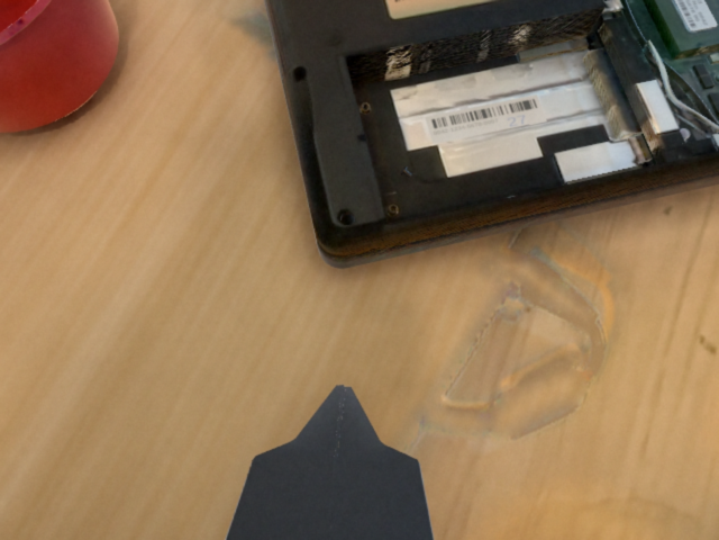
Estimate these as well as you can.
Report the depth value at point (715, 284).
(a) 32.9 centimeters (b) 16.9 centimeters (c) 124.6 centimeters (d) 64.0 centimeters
b

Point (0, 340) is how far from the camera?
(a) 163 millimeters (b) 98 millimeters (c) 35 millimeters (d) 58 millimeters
a

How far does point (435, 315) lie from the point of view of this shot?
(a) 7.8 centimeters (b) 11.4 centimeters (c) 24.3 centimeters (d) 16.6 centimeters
d

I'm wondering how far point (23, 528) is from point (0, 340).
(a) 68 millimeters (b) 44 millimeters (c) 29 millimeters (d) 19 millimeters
a

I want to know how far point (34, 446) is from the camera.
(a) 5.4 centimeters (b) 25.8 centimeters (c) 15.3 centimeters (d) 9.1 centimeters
c

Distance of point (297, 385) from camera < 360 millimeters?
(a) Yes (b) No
a

